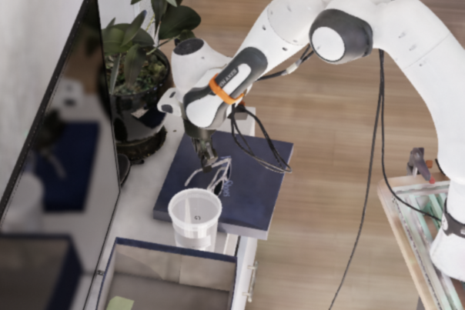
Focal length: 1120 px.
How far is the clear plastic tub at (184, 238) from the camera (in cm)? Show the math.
True size ≈ 9.6 cm
Edges: (173, 228), (216, 233)
Size in the image = √((216 − 173)² + (233 − 228)²) = 43 px
Distance from the camera = focal length × true size / size in the image = 1120 × 9.6 / 43 = 250.0 cm
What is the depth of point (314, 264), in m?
3.336
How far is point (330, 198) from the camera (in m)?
3.528
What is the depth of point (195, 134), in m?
2.527
